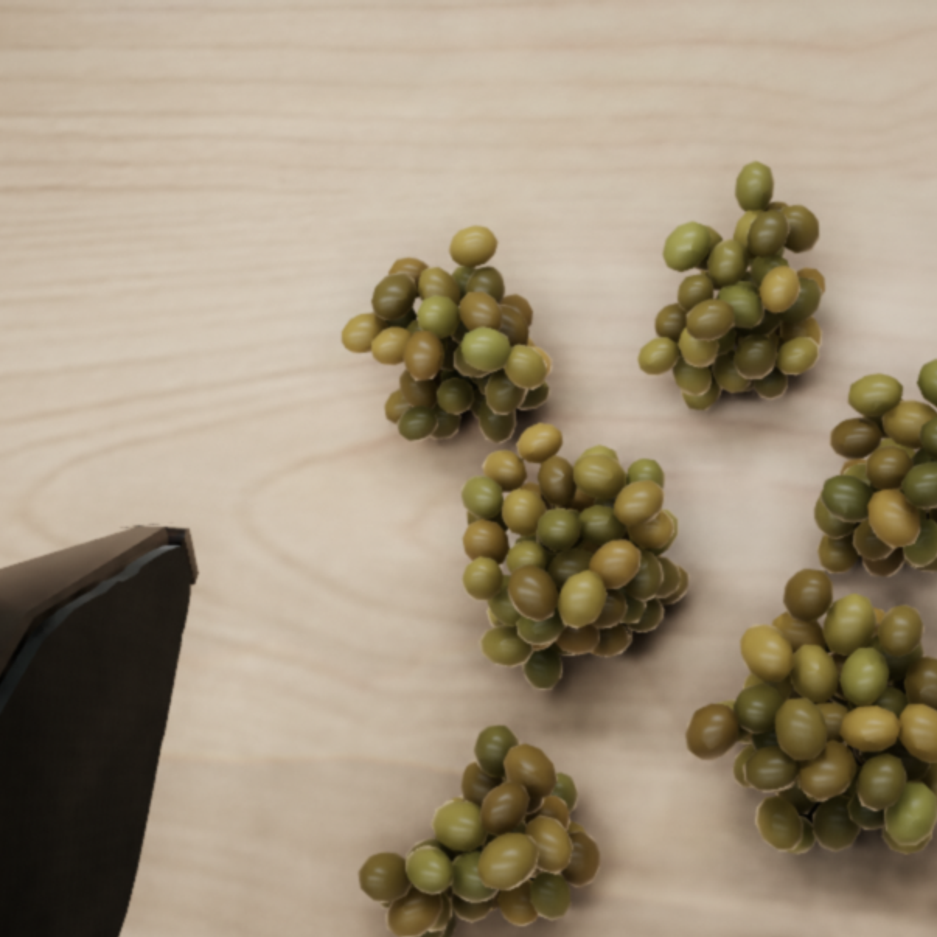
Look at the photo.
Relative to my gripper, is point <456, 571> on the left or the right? Pretty sure it's left.
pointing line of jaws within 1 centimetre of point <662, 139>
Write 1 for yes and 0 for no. 0
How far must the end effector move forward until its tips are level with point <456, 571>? About 1.5 centimetres along the axis.
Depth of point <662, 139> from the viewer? Estimated at 14.4 centimetres.
